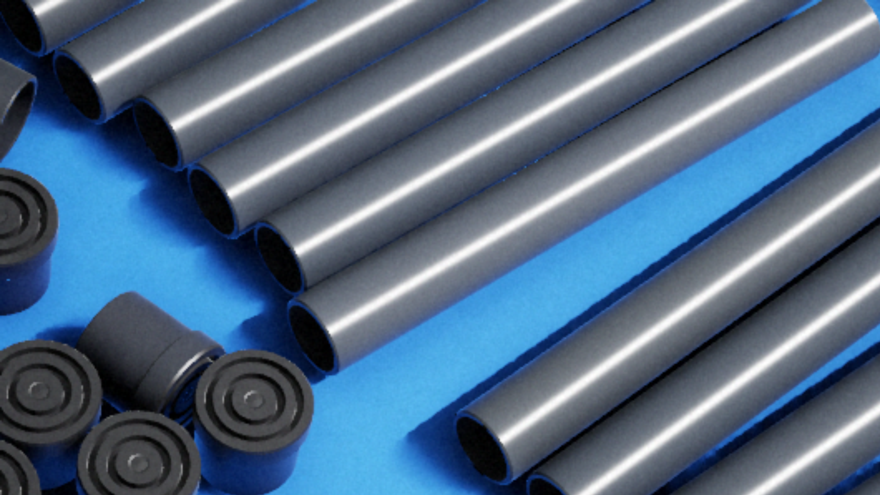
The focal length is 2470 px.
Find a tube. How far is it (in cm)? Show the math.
Position in the image: (748, 269)
Endpoints: (711, 235), (758, 303)
Size in pixels = √((758 - 711)² + (303 - 235)²) = 83 px
True size ≈ 2.5 cm
Distance = focal length · true size / size in pixels = 2470 · 2.5 / 83 = 74.4 cm
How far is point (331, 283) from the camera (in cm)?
70.6
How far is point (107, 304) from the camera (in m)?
0.68
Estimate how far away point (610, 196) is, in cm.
74.5
